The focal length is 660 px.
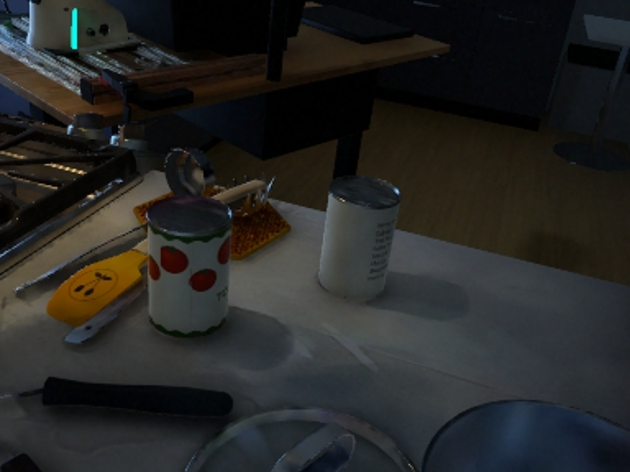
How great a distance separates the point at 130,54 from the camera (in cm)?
143.7

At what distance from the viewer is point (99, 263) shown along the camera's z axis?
67.9 cm

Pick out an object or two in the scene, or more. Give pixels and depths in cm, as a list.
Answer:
- black handled utensil (166, 400): 51.2 cm
- metal ladle (187, 174): 85.2 cm
- yellow spatula (107, 277): 65.7 cm

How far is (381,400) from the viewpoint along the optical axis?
564mm

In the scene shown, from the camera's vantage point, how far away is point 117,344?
1.944 feet

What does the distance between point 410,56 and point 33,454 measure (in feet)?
5.08

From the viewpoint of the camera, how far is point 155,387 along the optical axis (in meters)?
0.52

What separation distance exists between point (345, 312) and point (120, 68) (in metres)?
0.84

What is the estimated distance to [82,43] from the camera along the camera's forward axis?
134.0 cm

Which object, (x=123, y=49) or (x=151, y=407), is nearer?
(x=151, y=407)

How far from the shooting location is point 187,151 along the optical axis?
0.81m

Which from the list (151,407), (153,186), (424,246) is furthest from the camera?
(153,186)

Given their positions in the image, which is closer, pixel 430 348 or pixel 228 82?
pixel 430 348

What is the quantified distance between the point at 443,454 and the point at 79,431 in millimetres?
271

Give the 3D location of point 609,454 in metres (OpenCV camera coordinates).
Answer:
(0.212, 0.157, 0.466)

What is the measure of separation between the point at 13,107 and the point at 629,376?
7.592 ft

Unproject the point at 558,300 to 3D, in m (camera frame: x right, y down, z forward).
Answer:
(0.276, 0.073, 0.737)

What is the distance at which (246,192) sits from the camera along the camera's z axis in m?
0.81
